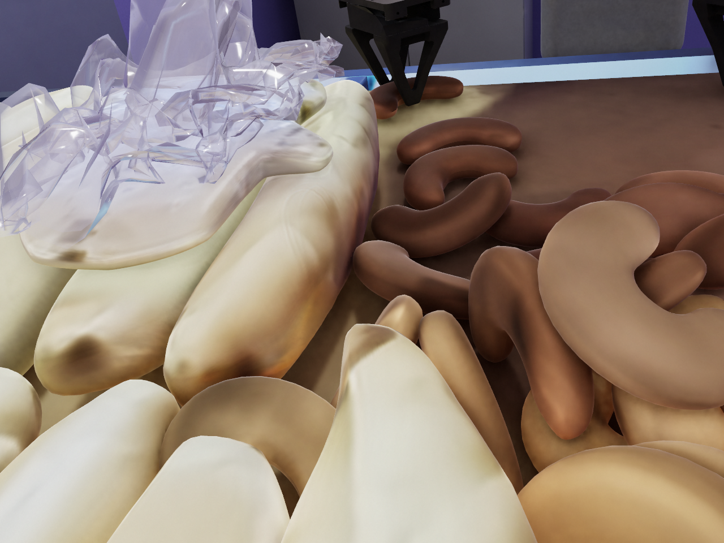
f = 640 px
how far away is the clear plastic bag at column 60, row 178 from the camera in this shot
302mm
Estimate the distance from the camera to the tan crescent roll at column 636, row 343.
203mm
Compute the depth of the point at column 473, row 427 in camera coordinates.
178mm
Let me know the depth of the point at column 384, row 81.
640mm
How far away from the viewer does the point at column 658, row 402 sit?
204mm
